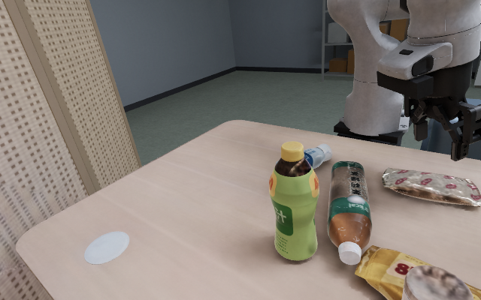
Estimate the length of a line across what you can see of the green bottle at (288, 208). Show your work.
True span ≈ 5.8 cm
Edges: (273, 208), (315, 208)
Span in pixels = 315 − 273 = 42 px
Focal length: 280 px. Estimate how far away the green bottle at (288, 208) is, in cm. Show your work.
Depth = focal length × true span / span in pixels = 280 × 5.8 / 42 = 38.7 cm
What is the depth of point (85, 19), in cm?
105.8
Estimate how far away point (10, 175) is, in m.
0.664
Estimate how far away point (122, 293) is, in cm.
41.2
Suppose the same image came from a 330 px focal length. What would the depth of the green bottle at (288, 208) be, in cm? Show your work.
Depth = focal length × true span / span in pixels = 330 × 5.8 / 42 = 45.6 cm
